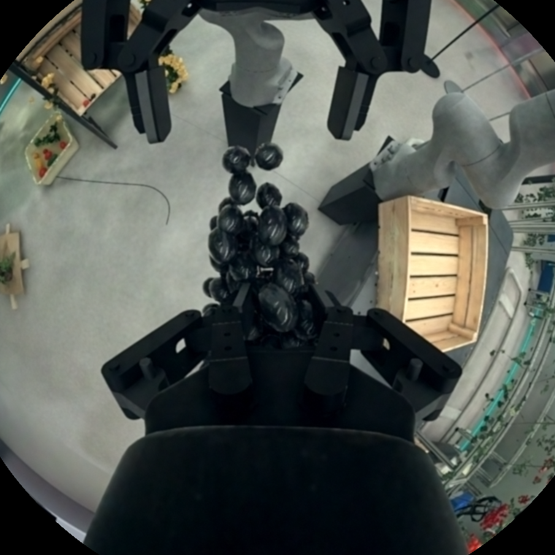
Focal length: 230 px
Is the wooden crate at (420, 214) or the spot at pixel (302, 228) the nearer one?
the spot at pixel (302, 228)
Please tell me whether the spot at pixel (373, 216) or the spot at pixel (387, 146) is farther from the camera.
the spot at pixel (373, 216)
Estimate the distance from the camera to the spot at pixel (292, 226). (Unit: inches)
5.9 inches
I'd like to know which is nearer the camera: the spot at pixel (286, 134) or the spot at pixel (264, 297).
the spot at pixel (264, 297)
how about the spot at pixel (129, 426), is it farther than 100 inches from the camera
no
How far is the spot at pixel (292, 226) located from the spot at pixel (373, 216), in inches?
28.2 inches
How far apart are the spot at pixel (129, 426) and the wooden crate at (420, 214) in real space, point to point, in inches?
73.9 inches
